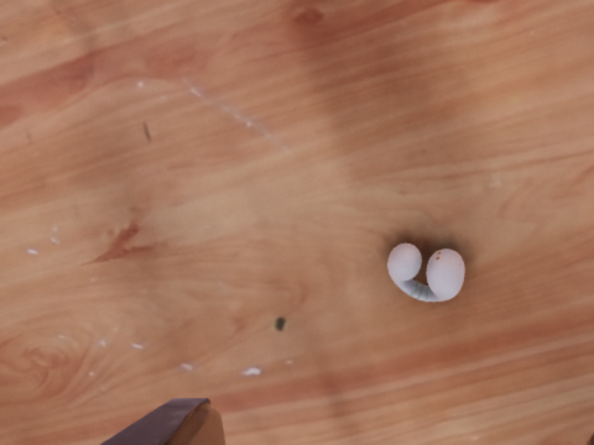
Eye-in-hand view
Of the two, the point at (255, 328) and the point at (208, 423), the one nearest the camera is the point at (208, 423).
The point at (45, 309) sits 35.5 cm from the camera.
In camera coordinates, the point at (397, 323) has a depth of 33.3 cm.
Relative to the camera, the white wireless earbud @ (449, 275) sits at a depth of 30.5 cm.
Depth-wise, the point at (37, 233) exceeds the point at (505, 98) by 4.8 cm.
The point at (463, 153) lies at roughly 30.3 cm from the camera.
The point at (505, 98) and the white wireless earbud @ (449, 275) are 6.3 cm apart.
